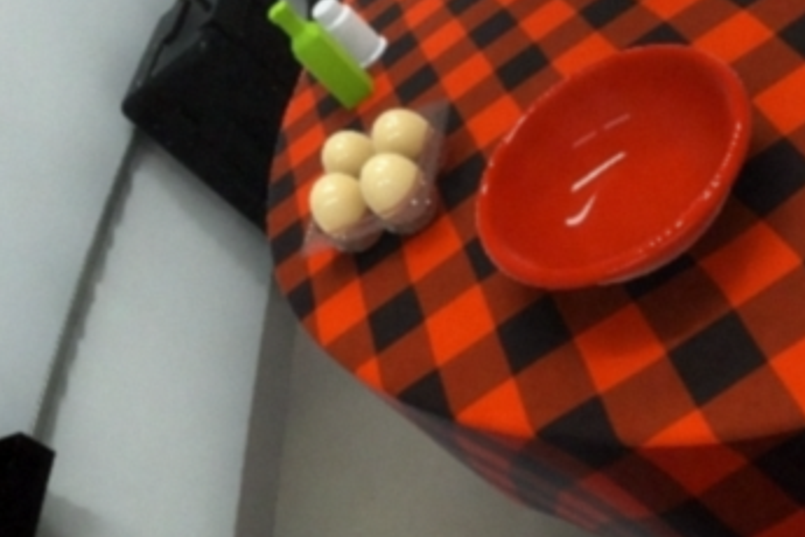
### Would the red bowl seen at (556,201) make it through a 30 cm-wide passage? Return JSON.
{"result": true}

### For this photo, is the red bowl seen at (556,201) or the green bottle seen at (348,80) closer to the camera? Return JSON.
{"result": "red bowl"}

